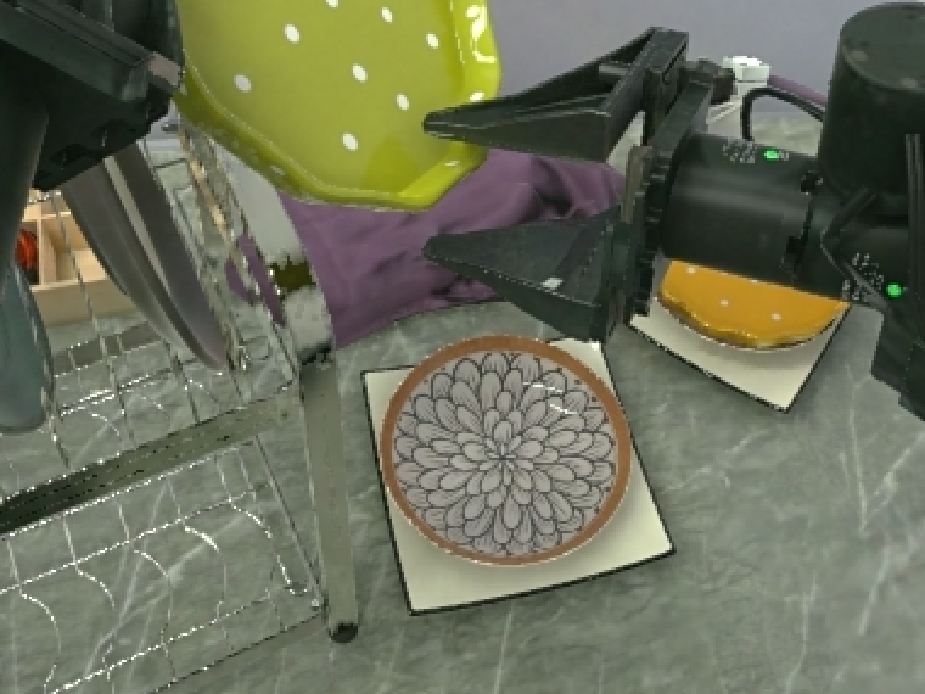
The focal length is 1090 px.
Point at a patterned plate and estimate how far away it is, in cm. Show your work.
Position in the image: (531, 468)
Edge pixels: (380, 451), (632, 451)
Apparent size = 632 - 380 = 252 px
Actual size ≈ 20.5 cm
Distance from the camera = focal length × actual size / apparent size = 1090 × 20.5 / 252 = 88.7 cm
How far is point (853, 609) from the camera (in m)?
0.880
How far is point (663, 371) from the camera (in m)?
1.001
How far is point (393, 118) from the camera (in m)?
0.451
